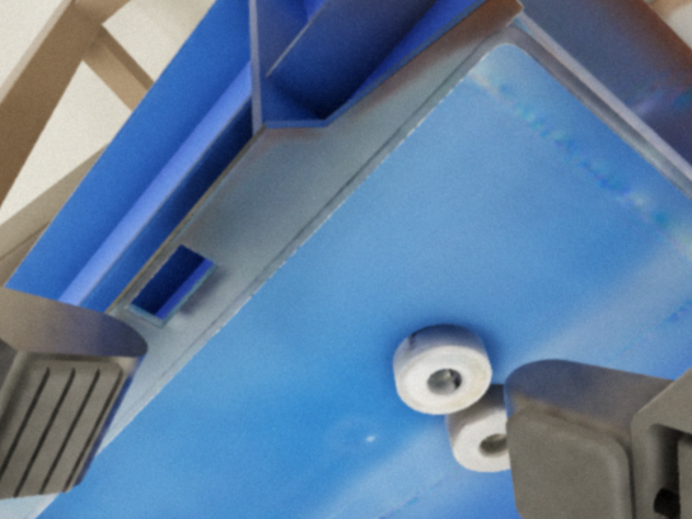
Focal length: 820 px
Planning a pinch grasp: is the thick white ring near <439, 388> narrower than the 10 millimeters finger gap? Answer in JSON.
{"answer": false}

